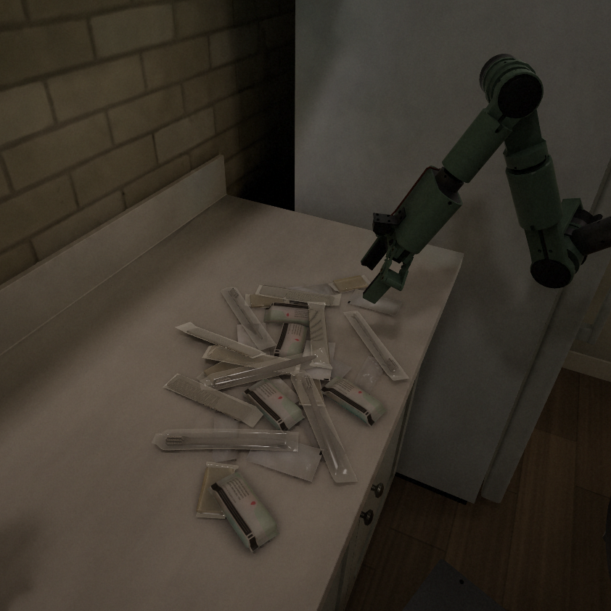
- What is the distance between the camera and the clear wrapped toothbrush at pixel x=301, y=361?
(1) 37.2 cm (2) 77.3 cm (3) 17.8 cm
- (2) 77.3 cm
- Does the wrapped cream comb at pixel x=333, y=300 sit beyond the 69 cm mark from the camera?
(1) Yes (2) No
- (1) Yes
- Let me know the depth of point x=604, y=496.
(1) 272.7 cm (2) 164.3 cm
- (2) 164.3 cm
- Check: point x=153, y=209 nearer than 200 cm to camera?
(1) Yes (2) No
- (1) Yes
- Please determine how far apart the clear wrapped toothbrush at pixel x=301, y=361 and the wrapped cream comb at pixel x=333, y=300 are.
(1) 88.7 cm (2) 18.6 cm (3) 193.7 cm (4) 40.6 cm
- (2) 18.6 cm
